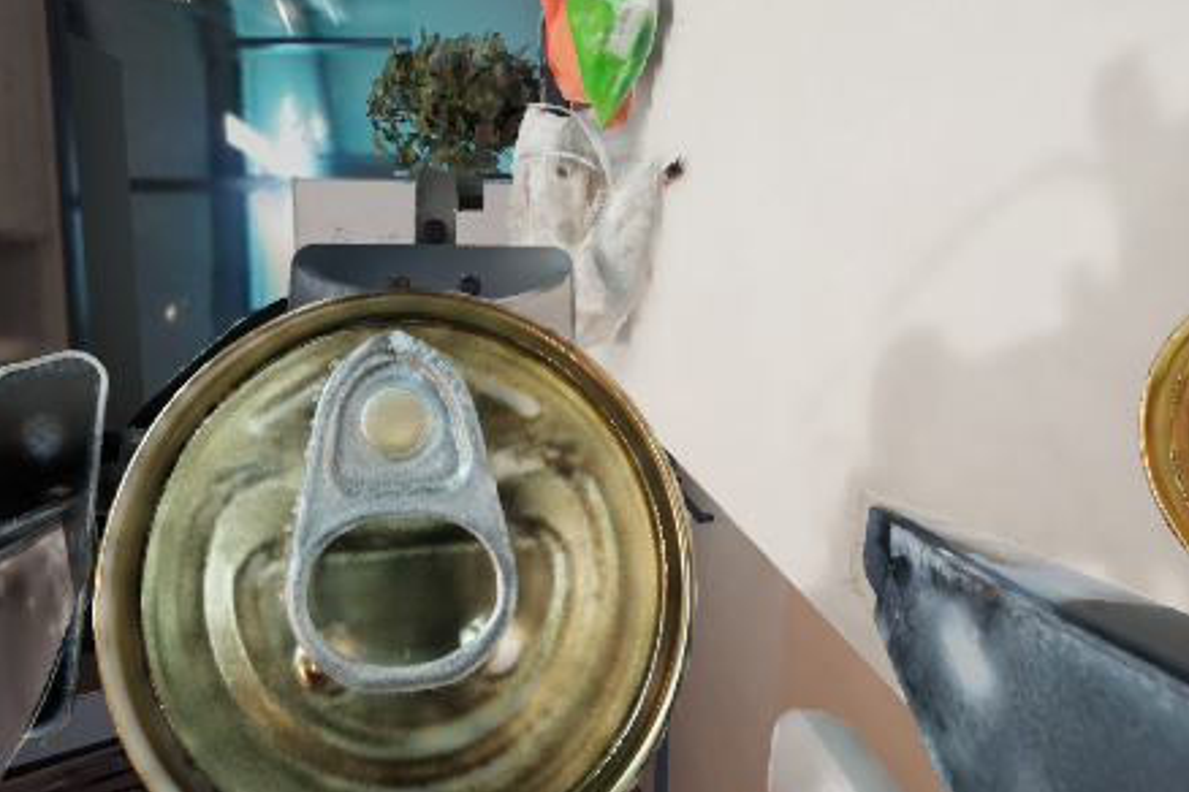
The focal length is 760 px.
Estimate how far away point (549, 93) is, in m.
0.89
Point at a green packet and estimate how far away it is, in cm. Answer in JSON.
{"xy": [612, 58], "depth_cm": 65.2}
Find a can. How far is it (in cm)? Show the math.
Pixel: (454, 625)
Endpoints: (98, 561), (694, 561)
Size in the image = 694 - 98 = 596 px
True size ≈ 5.4 cm
Depth = focal length * true size / size in the image = 760 * 5.4 / 596 = 6.9 cm
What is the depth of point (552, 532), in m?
0.07
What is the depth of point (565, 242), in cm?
72.4
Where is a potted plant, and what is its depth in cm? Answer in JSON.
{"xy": [489, 96], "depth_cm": 90.5}
